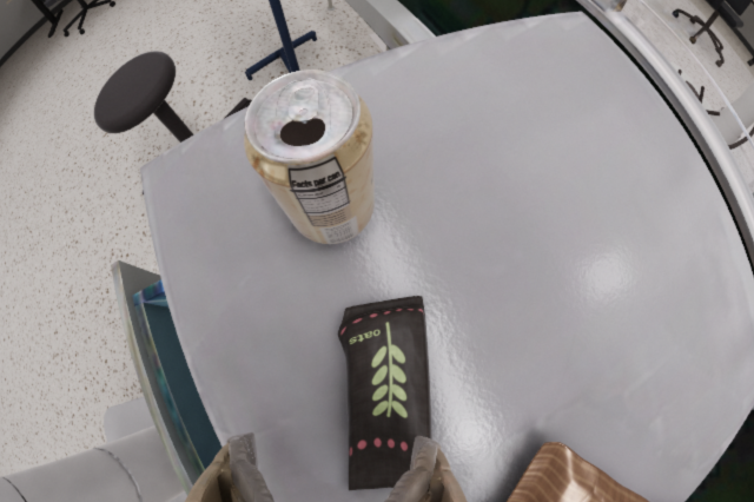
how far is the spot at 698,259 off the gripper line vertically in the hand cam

0.103 m up.

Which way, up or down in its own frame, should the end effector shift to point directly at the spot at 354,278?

Up.

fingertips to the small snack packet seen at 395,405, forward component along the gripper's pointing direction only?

About 0.036 m.

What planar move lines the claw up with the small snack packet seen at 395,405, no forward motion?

0.040 m right / 0.011 m up.

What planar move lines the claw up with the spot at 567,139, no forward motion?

0.221 m right / 0.223 m up.

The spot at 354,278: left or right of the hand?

Right.

